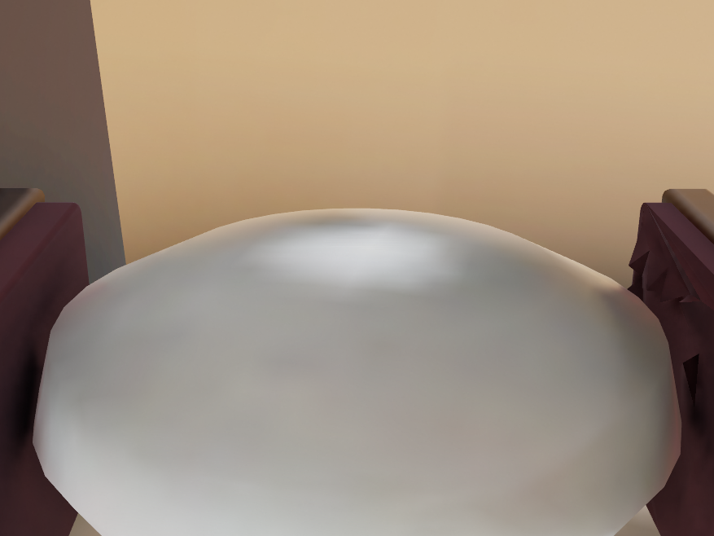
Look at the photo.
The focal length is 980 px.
**Tell me the distance from the viewpoint to point 79,528. Answer in mm.**
78 mm

**Tell me the distance from the viewpoint to point 301,253. Answer in mm.**
64 mm

**Tell me the distance from the viewpoint to point 285,394. Answer in mm.**
50 mm

**Tell me the distance from the viewpoint to point 483,371. Answer in mm.**
52 mm

**Tell me the distance from the viewpoint to point 640,235. Answer in mm.**
73 mm

